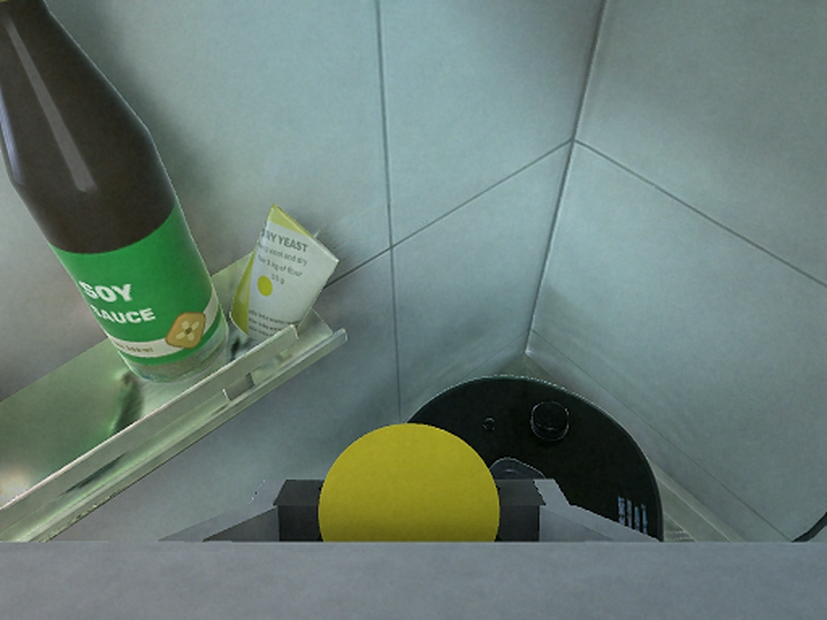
Q1. Is the fingertip distance to the sachet shorter than 3.7 inches?
(A) Yes
(B) No
A1. B

Q2. how far from the soy sauce bottle @ (92,150) are the gripper tips right now
(A) 7.0 inches
(B) 4.3 inches
A2. A

